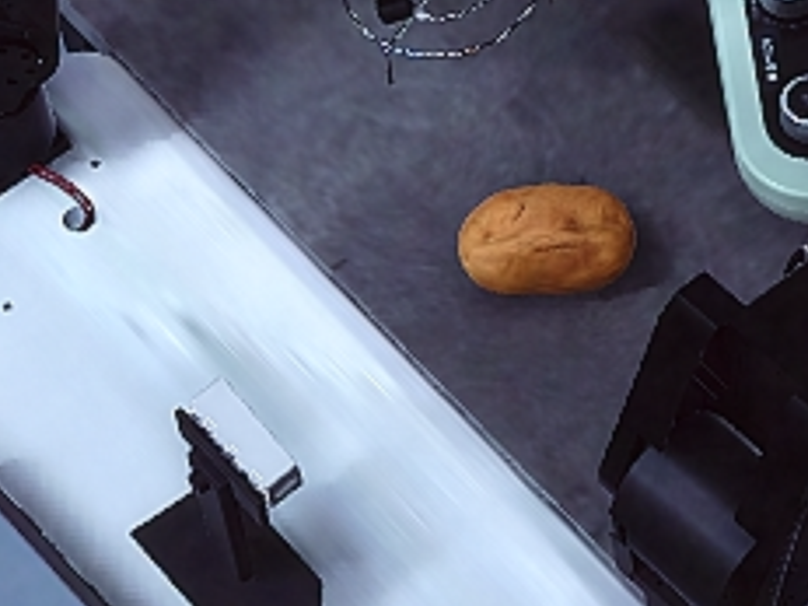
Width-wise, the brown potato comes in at 0.2ft.
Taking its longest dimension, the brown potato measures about 0.3ft.
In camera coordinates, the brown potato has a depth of 5.6ft.
